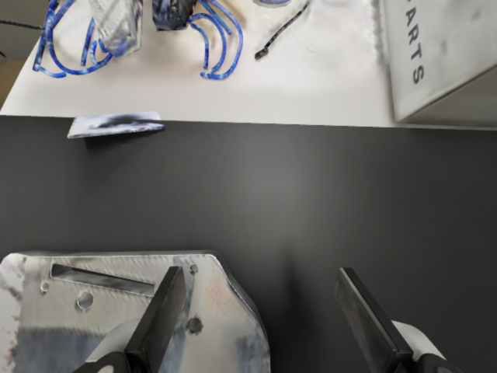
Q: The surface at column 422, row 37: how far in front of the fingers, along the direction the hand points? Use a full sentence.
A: Counting only the direction the gripper points, the surface at column 422, row 37 is ahead of the jaw tips by 5.7 inches.
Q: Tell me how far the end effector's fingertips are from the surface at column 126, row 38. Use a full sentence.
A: The gap between the jaw tips and the surface at column 126, row 38 is about 12.2 inches.
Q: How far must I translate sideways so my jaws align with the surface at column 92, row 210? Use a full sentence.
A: Centering the tool tip on the surface at column 92, row 210 calls for a sideways translation of 6.8 inches left.
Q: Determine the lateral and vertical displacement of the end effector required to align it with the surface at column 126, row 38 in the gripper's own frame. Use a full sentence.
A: To center the surface at column 126, row 38 on the tool axis, the gripper moves 6.4 inches left and 7.5 inches up.
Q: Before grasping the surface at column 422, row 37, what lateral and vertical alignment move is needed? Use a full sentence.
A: Before approaching the surface at column 422, row 37, the arm must first move 7.3 inches right and 7.0 inches up.
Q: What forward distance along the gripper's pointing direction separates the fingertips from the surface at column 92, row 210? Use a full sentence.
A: The approach-axis offset between the TCP and the surface at column 92, row 210 is 2.9 inches.
